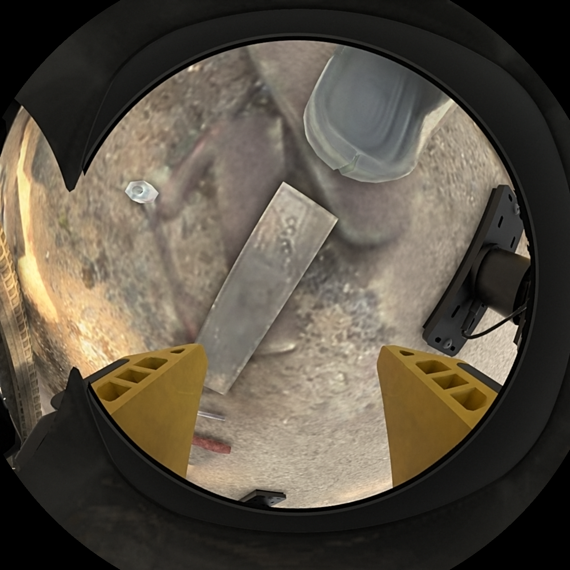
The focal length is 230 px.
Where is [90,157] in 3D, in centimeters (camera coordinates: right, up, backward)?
(-1.3, 0.9, -1.0)

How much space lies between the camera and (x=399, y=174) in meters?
0.114

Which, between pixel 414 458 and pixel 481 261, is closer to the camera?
pixel 414 458

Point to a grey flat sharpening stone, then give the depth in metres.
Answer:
(258, 271), 0.163 metres

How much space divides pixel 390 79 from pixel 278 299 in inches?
7.47

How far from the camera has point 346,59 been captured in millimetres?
91

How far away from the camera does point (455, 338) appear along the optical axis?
0.644 ft

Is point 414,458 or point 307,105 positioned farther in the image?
point 307,105

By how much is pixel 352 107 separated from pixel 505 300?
7.62 inches

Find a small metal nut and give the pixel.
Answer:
[138, 197]

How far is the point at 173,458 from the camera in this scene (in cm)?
6.1

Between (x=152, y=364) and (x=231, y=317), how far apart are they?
0.097 m

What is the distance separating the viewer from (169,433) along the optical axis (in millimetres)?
63

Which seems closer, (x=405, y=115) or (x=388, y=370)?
(x=388, y=370)

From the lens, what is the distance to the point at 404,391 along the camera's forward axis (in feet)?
0.221

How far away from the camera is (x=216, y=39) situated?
0.027ft

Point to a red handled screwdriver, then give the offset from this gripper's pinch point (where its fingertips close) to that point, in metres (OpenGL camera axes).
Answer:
[220,445], offset (-0.089, -0.185, -0.147)

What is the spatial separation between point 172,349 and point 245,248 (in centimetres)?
9.0

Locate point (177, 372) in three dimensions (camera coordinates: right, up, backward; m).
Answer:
(-0.040, -0.033, -0.074)

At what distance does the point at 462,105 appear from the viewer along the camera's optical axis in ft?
0.027
